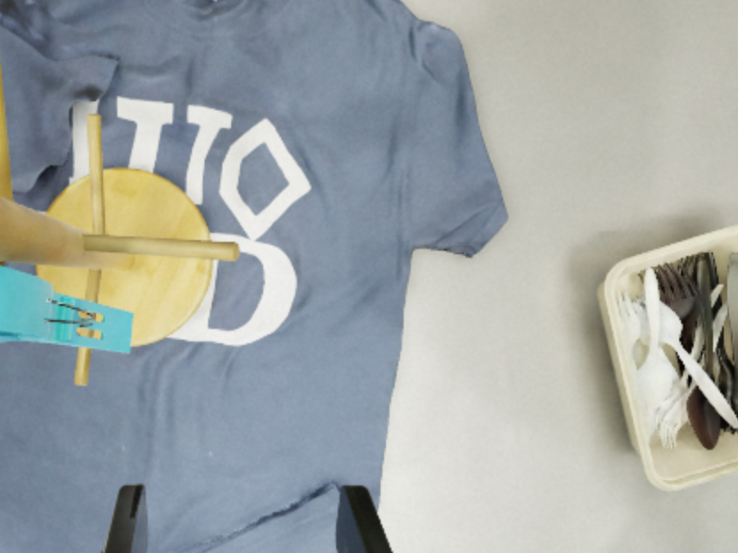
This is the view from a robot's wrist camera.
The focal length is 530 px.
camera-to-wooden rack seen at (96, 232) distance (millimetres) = 325
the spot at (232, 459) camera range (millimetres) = 482
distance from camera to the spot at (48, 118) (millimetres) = 411
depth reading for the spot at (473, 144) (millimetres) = 549
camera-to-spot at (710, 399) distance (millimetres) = 606
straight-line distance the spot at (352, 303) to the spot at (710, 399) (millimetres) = 345
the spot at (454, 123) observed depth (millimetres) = 553
